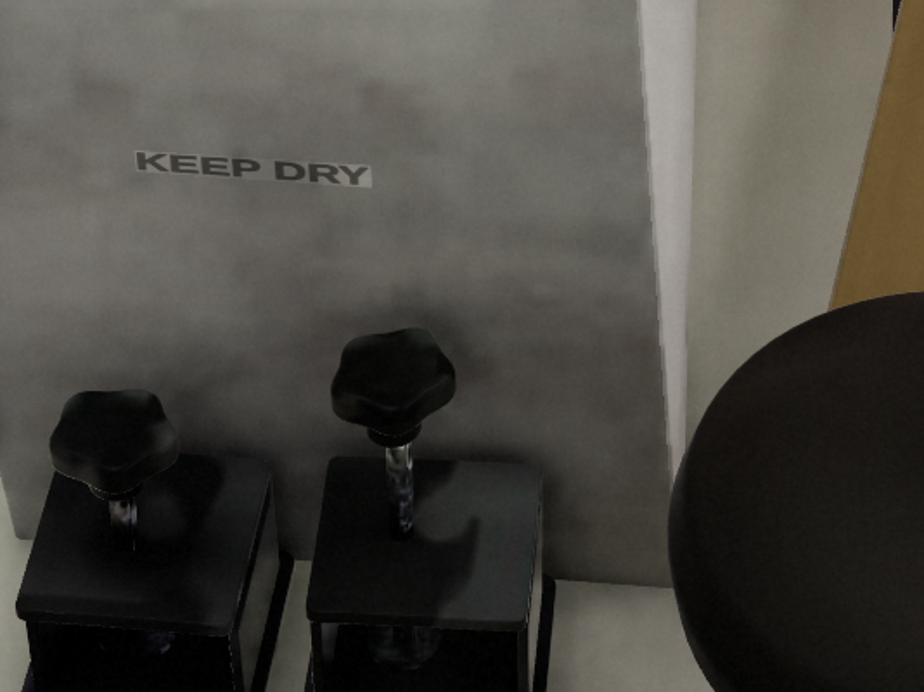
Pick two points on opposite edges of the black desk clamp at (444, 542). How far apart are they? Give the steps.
True span ≈ 8.2 cm
Edges: (316, 534), (541, 549)
Apparent span = √((541 − 316)² + (549 − 534)²) = 225 px
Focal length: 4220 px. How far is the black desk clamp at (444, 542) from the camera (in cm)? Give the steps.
Distance from the camera = focal length × true span ÷ apparent span = 4220 × 8.2 ÷ 225 = 153.8 cm
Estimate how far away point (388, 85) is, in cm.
142.4
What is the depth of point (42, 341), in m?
1.539
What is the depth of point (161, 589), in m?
1.523
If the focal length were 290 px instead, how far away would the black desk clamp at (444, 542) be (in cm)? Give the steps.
Distance from the camera = focal length × true span ÷ apparent span = 290 × 8.2 ÷ 225 = 10.6 cm
